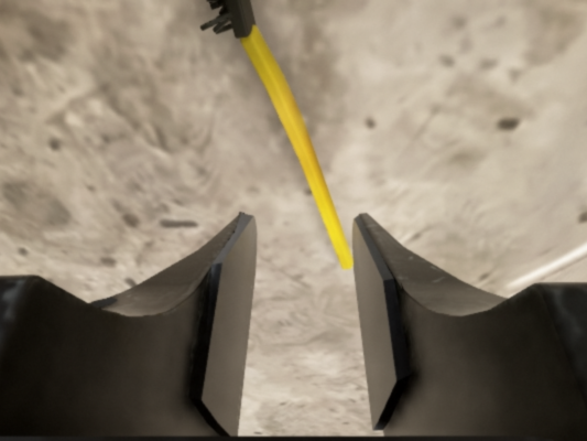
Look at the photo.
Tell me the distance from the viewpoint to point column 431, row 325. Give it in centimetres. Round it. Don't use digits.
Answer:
Seven centimetres
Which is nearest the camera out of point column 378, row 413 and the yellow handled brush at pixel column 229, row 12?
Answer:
Point column 378, row 413
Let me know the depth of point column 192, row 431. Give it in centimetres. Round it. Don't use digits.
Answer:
Eight centimetres
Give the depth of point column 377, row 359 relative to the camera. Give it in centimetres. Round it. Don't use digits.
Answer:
Ten centimetres
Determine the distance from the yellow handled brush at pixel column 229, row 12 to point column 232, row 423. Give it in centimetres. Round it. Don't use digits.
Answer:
Twelve centimetres
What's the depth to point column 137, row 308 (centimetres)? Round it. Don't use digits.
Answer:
Seven centimetres
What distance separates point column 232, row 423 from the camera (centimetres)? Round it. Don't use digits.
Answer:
Eleven centimetres
